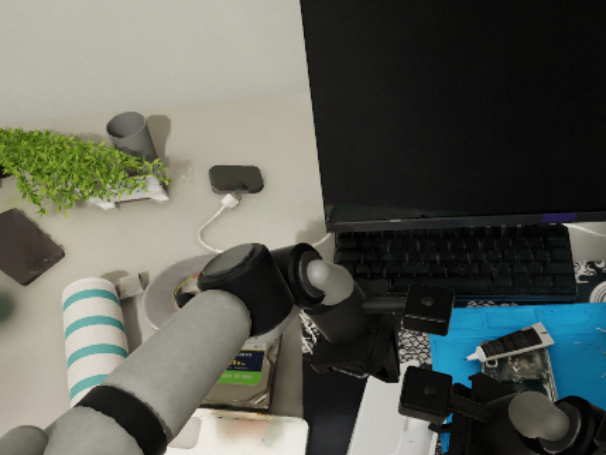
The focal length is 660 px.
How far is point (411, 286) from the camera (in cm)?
61.2
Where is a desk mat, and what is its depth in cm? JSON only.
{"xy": [327, 451], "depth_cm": 72.5}
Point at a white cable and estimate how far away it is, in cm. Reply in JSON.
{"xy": [230, 201], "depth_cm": 95.7}
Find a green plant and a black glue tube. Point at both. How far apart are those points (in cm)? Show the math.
Green plant: at (37, 150), depth ≈ 94.0 cm
Black glue tube: at (500, 346), depth ≈ 74.7 cm
Difference across the image ≈ 65.7 cm
Depth difference = 94.0 − 74.7 = 19.3 cm
Distance = √(difference across the image² + depth difference²) = √(65.7² + 19.3²) = 68.5 cm
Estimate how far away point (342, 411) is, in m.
0.750
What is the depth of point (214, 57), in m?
1.049
